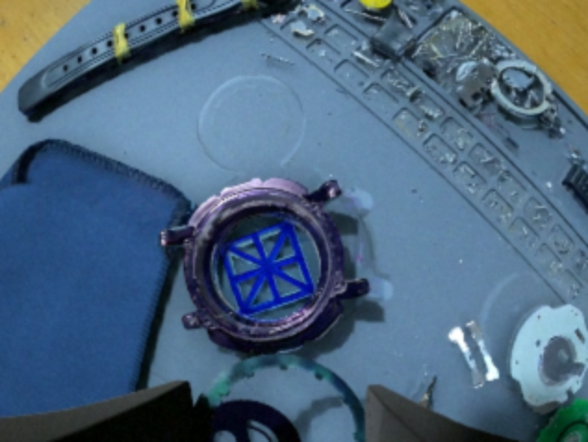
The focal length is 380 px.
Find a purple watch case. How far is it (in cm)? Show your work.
Position in the image: (279, 275)
Endpoints: (241, 183), (289, 350)
Span in pixels = sqrt((289 - 241)^2 + (350 - 183)^2) = 174 px
Actual span: about 5.3 cm
Distance from the camera = focal length * actual span / span in pixels = 380 * 5.3 / 174 = 11.6 cm
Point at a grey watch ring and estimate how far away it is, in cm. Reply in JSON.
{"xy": [225, 379], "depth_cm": 7.5}
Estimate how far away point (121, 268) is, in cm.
12.4
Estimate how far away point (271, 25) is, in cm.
14.4
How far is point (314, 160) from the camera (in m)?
0.134
